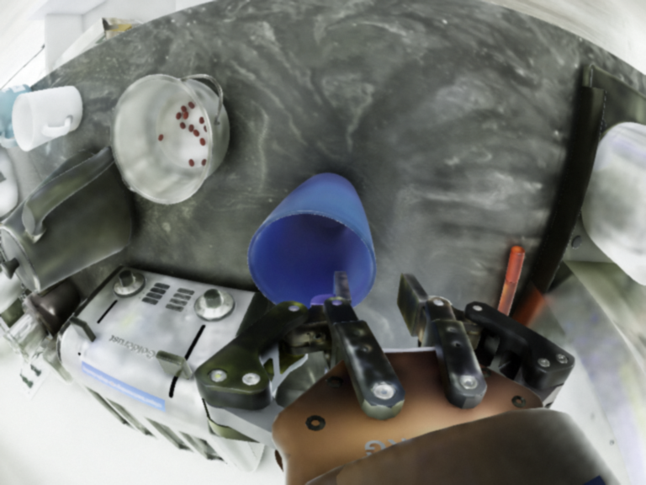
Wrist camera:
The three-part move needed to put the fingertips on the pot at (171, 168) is 20.2 cm to the left, 7.2 cm up and 13.5 cm forward.
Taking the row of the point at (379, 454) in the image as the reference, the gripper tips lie above it.
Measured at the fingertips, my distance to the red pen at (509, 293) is 24.2 cm.
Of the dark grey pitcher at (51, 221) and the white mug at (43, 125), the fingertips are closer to the dark grey pitcher.
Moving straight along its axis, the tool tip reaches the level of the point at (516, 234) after 11.5 cm.
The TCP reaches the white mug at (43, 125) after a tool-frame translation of 34.8 cm to the left, 14.7 cm up and 6.1 cm forward.
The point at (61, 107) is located 39.8 cm from the end effector's fingertips.
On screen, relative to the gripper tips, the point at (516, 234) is higher.
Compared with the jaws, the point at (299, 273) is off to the left.
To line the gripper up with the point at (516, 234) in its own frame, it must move 0.3 cm up.
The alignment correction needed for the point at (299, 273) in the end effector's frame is 5.1 cm to the left and 1.9 cm down.
